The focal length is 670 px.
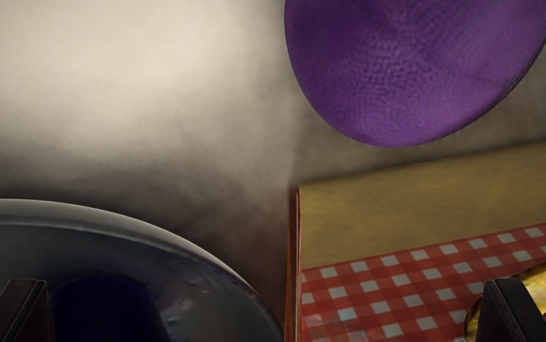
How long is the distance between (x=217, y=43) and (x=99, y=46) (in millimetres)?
39

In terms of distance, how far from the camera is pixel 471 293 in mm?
217

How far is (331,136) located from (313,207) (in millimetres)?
29

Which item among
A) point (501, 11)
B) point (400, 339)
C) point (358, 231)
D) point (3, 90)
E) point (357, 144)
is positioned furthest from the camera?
point (357, 144)

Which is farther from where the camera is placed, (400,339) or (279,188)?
(279,188)

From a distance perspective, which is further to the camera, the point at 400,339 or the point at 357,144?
the point at 357,144

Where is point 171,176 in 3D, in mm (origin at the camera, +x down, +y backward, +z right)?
(2, -265, -40)

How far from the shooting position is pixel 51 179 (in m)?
0.253

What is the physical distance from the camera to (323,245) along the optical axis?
0.803ft

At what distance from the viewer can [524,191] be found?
26.4 centimetres

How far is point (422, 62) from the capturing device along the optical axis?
0.582 ft

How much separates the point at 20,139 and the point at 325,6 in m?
0.123

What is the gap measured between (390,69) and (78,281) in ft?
0.548

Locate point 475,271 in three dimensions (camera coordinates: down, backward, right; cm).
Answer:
(3.4, -22.6, 6.8)

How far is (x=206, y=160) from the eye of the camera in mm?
264

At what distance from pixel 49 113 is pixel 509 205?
0.566ft

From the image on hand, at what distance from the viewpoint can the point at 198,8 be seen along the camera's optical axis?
22.0cm

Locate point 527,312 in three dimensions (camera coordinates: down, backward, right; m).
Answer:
(0.025, -0.121, 0.046)

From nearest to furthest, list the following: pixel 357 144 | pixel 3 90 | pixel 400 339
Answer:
pixel 400 339 < pixel 3 90 < pixel 357 144

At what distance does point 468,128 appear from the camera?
283 mm

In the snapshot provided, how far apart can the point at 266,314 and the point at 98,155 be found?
93mm

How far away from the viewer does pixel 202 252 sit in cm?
25.3

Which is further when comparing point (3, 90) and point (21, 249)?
point (21, 249)
